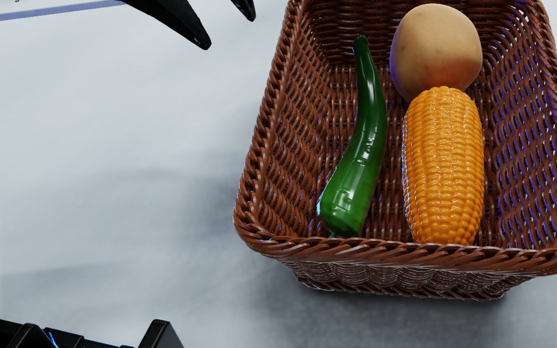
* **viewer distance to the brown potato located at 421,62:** 46.2 centimeters
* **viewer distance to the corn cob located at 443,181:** 38.6 centimeters
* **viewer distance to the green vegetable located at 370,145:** 44.1 centimeters
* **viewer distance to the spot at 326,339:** 38.1 centimeters
